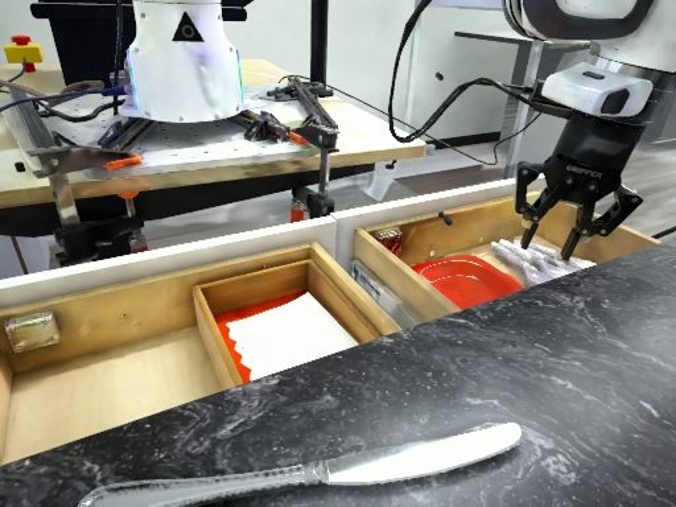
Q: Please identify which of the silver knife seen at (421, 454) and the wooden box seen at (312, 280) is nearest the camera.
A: Looks like the silver knife.
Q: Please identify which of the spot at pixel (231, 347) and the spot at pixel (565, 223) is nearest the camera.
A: Looks like the spot at pixel (231, 347).
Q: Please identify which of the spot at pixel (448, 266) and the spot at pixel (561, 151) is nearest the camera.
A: Looks like the spot at pixel (561, 151).
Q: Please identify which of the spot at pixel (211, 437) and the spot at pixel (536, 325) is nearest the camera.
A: Looks like the spot at pixel (211, 437).
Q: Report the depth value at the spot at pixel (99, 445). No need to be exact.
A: Close to 10 in.
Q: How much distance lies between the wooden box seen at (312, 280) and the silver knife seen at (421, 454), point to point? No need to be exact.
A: Estimated: 15 in.
